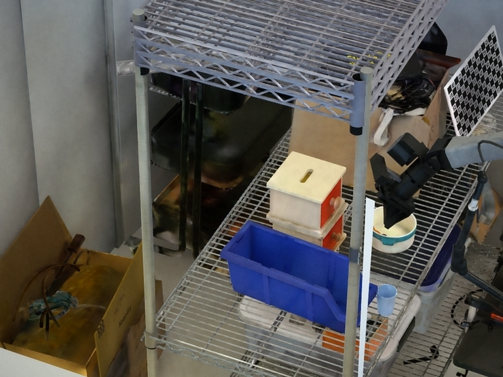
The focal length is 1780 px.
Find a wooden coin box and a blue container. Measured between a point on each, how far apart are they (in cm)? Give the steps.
Wooden coin box: pixel (315, 203), depth ≈ 430.9 cm
Blue container: pixel (287, 263), depth ≈ 435.7 cm
Offset across the image ≈ 16.2 cm
Depth offset = 435.7 - 430.9 = 4.8 cm
Straight-line distance = sqrt(offset across the image^2 + depth offset^2) = sqrt(16.2^2 + 4.8^2) = 16.9 cm
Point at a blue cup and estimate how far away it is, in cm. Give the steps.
Pixel: (389, 296)
Edge pixels: (386, 284), (386, 316)
Size in the image = 316 - 284 = 32 px
Real size ≈ 7.7 cm
Distance = focal length * real size / size in the image = 1780 * 7.7 / 32 = 428.3 cm
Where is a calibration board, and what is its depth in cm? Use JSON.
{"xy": [477, 97], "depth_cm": 482.1}
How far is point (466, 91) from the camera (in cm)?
476.6
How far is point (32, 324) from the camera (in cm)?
493.3
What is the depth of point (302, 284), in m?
4.189
